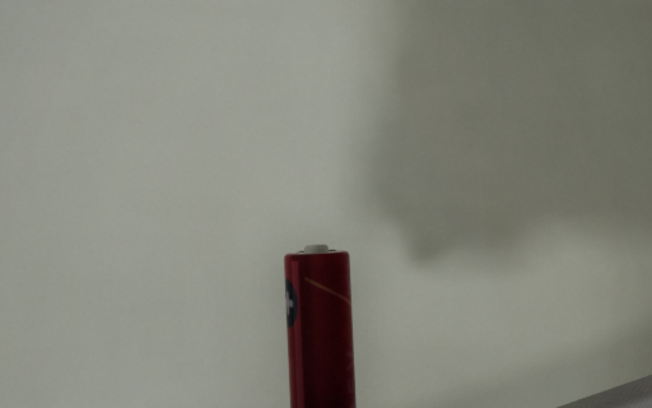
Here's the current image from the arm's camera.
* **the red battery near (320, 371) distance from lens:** 111 millimetres.
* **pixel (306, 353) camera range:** 111 millimetres.
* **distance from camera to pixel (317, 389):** 111 millimetres.
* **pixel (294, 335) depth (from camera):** 113 millimetres.
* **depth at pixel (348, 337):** 113 millimetres.
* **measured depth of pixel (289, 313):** 114 millimetres.
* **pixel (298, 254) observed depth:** 113 millimetres.
